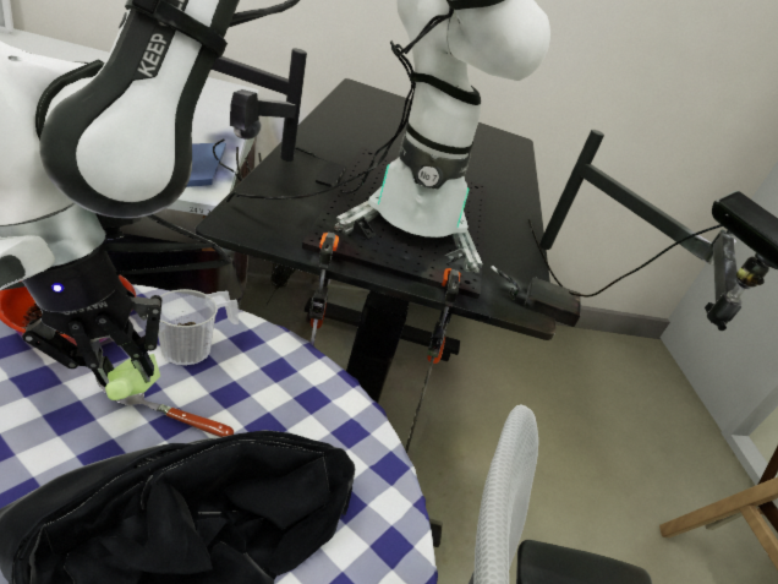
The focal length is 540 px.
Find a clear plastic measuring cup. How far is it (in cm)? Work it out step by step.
Location: (185, 350)
Opposite edges: (196, 363), (200, 291)
Size in pixels = sqrt((200 - 196)^2 + (363 - 291)^2) = 72 px
Real size: about 10.8 cm
Distance = focal length * real size / size in pixels = 540 * 10.8 / 72 = 81.0 cm
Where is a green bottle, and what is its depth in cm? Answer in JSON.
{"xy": [121, 387], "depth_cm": 58.0}
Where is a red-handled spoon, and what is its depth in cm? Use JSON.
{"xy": [207, 423], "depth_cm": 73.1}
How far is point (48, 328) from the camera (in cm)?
56.0
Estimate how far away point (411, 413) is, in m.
1.875
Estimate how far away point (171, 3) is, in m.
0.397
